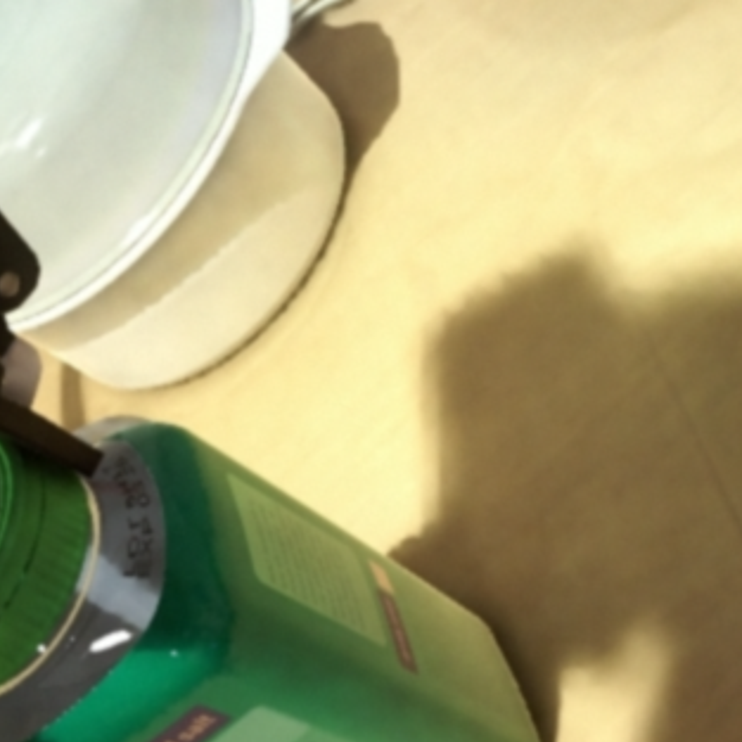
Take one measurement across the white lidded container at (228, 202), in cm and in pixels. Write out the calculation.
Real size ≈ 17.2 cm
Edges: (97, 379), (316, 85)
Apparent size = sqrt((316 - 97)^2 + (379 - 85)^2) = 367 px
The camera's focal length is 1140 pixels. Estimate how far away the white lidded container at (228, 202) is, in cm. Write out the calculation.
Depth = focal length * real size / apparent size = 1140 * 17.2 / 367 = 53.4 cm
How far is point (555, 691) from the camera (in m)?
0.376
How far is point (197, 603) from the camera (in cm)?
24.5
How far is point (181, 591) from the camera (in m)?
0.246
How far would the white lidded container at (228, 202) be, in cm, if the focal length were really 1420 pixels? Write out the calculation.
Depth = focal length * real size / apparent size = 1420 * 17.2 / 367 = 66.6 cm
